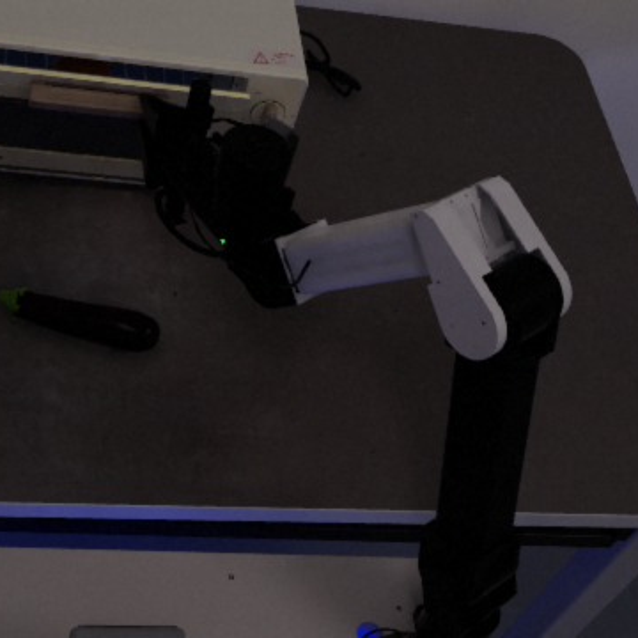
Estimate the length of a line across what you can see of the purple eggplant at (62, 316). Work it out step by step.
Physical size ≈ 15.9 cm
Opposite edges: (5, 305), (160, 336)
Apparent size = √((160 - 5)² + (336 - 305)²) = 158 px
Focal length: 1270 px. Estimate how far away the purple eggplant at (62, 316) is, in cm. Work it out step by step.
Depth = focal length · physical size / apparent size = 1270 · 15.9 / 158 = 127.8 cm
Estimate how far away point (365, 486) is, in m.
1.26
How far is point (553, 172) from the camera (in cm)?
162.5
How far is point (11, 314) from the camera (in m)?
1.29
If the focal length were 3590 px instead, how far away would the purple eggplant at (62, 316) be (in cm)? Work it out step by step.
Depth = focal length · physical size / apparent size = 3590 · 15.9 / 158 = 361.3 cm
